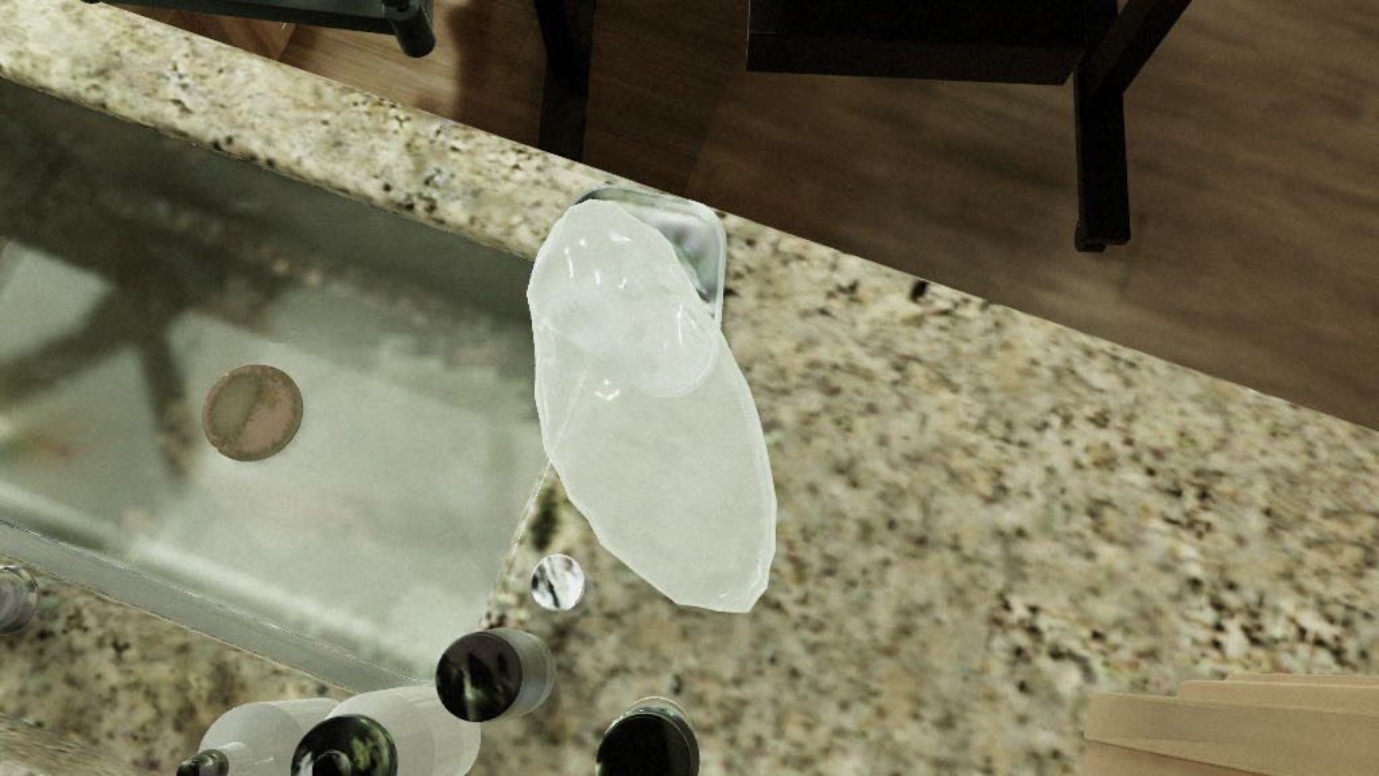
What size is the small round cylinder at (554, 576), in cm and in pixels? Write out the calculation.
Physical size ≈ 4.6 cm
Opposite edges: (545, 557), (570, 608)
Size in pixels = √((570 - 545)² + (608 - 557)²) = 57 px
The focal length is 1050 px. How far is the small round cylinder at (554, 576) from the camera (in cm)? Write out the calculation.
Depth = focal length × physical size / size in pixels = 1050 × 4.6 / 57 = 84.7 cm
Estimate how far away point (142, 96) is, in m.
1.00
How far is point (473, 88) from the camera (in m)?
2.02
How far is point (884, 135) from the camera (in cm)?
199.8
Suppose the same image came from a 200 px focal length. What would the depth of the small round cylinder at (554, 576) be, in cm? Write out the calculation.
Depth = focal length × physical size / size in pixels = 200 × 4.6 / 57 = 16.1 cm
